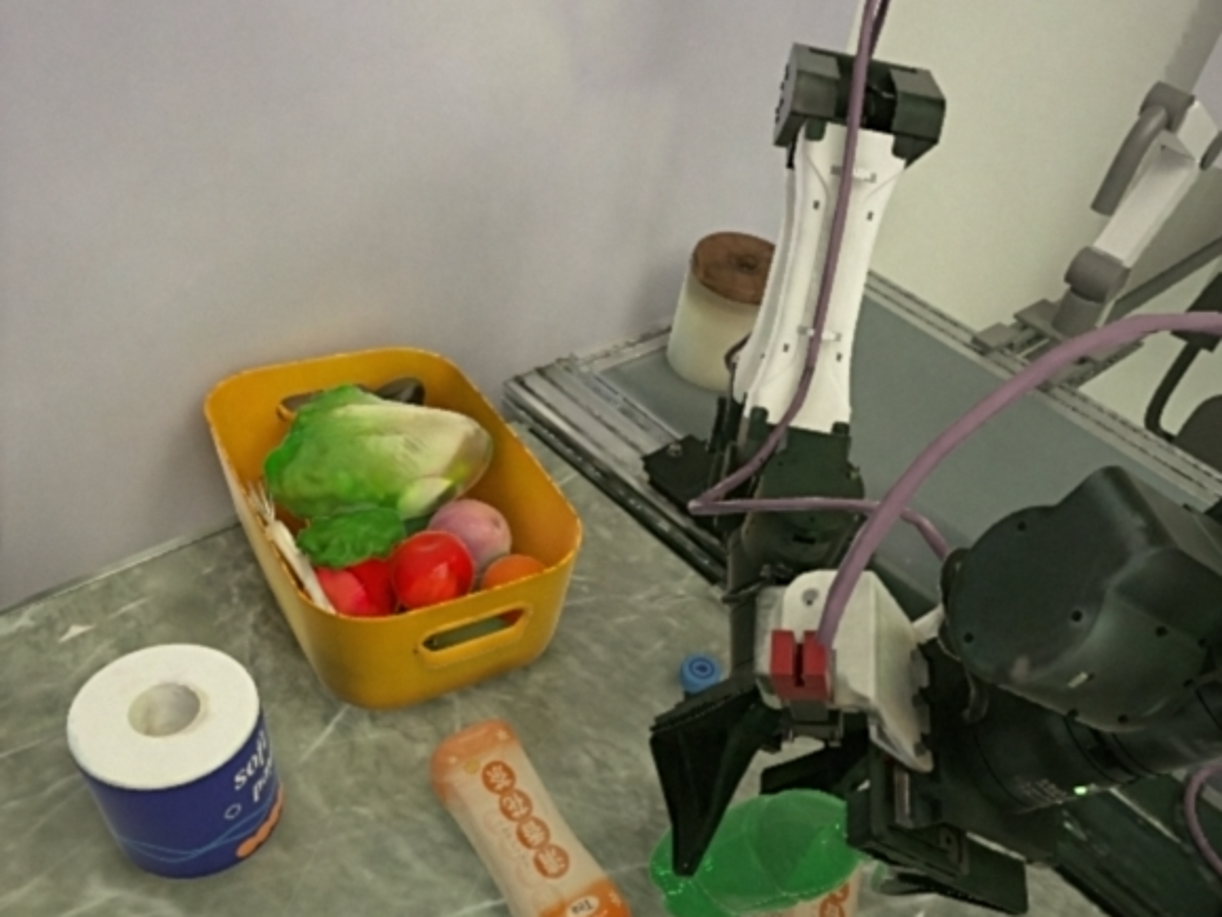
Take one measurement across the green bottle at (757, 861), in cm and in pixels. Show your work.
True span: about 6.0 cm
Edge pixels: (737, 803), (776, 912)
Apparent span = sqrt((776 - 737)^2 + (912 - 803)^2) = 116 px
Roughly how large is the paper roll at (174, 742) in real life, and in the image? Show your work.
True span: about 14.7 cm
Edge pixels: (130, 653), (235, 864)
Apparent span = sqrt((235 - 130)^2 + (864 - 653)^2) = 236 px
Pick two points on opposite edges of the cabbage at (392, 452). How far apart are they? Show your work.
True span: about 16.9 cm
Edge pixels: (274, 450), (492, 454)
Apparent span = sqrt((492 - 274)^2 + (454 - 450)^2) = 218 px
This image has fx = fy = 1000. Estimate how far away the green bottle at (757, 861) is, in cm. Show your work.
Distance from the camera = focal length * true span / apparent span = 1000 * 6.0 / 116 = 51.7 cm
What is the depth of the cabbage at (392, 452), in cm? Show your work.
Distance from the camera = focal length * true span / apparent span = 1000 * 16.9 / 218 = 77.5 cm
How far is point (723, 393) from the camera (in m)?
1.100
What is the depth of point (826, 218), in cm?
60.0
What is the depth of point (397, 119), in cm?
80.4
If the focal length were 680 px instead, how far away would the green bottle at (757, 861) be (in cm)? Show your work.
Distance from the camera = focal length * true span / apparent span = 680 * 6.0 / 116 = 35.2 cm
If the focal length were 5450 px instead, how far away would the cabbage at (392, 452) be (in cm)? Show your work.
Distance from the camera = focal length * true span / apparent span = 5450 * 16.9 / 218 = 422.5 cm
